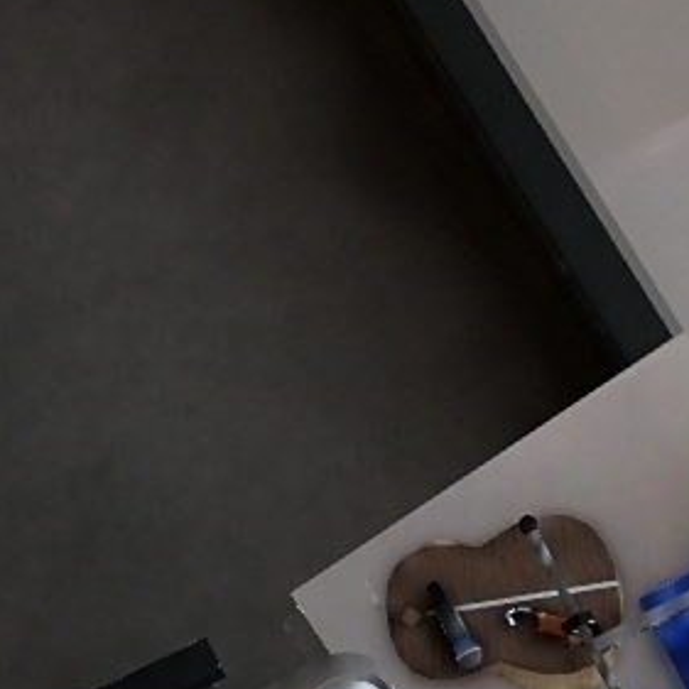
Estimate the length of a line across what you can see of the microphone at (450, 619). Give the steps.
Physical span ≈ 8.0 cm
Edges: (432, 581), (474, 666)
Span in pixels = √((474 − 432)² + (666 − 581)²) = 95 px
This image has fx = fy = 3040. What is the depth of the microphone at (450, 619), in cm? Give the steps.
Depth = focal length × physical span ÷ span in pixels = 3040 × 8.0 ÷ 95 = 256.0 cm
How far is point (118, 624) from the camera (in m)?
3.233
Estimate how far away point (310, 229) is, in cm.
333.9
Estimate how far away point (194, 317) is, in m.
3.314
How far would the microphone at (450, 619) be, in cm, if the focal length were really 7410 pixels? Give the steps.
Depth = focal length × physical span ÷ span in pixels = 7410 × 8.0 ÷ 95 = 624.0 cm
